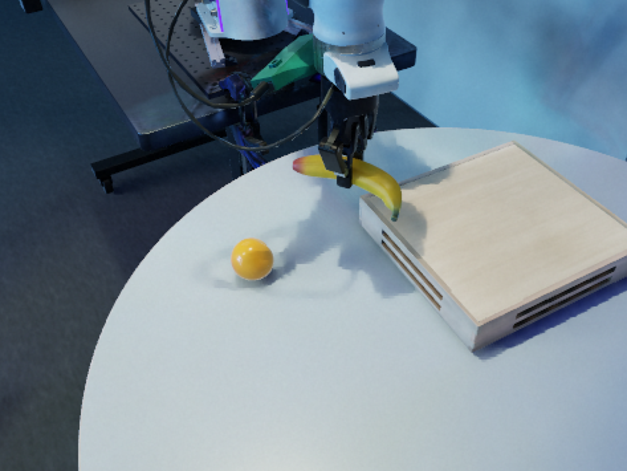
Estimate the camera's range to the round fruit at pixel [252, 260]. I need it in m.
Approximately 0.853 meters.
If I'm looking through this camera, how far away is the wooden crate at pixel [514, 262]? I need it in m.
0.826 meters from the camera.
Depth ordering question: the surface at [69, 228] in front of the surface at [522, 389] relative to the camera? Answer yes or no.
No
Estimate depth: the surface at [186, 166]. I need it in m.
Its depth is about 2.341 meters.
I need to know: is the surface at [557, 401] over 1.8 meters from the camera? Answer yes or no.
No
